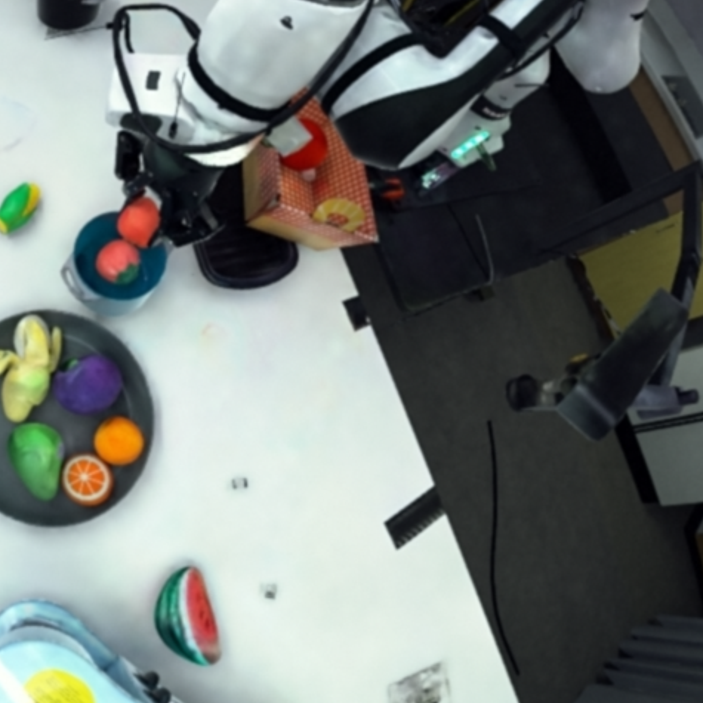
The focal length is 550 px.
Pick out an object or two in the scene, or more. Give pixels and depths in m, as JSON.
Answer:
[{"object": "orange toy fruit", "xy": [114, 443], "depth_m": 0.574}, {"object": "light red toy food", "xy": [138, 233], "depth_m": 0.526}, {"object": "light blue toy appliance", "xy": [39, 687], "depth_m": 0.342}]

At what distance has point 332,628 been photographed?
70.9 centimetres

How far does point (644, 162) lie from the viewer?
1309mm

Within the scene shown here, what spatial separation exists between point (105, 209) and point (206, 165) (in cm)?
33.6

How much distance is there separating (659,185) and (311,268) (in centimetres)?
60.3

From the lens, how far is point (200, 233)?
18.97 inches

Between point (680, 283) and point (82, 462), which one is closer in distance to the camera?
point (82, 462)

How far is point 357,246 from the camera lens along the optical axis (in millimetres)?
1863

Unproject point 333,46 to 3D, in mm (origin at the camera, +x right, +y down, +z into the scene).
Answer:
(-11, -195, 316)

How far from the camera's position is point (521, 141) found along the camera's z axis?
1.13 meters

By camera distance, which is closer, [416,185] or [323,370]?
[323,370]

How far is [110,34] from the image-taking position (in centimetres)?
71.9

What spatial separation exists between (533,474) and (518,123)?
4.623ft

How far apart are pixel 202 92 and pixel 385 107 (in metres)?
0.13

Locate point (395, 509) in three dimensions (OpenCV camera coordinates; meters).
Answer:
(0.067, 0.239, 0.807)

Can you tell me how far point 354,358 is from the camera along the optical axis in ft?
2.72

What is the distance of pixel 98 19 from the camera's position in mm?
712
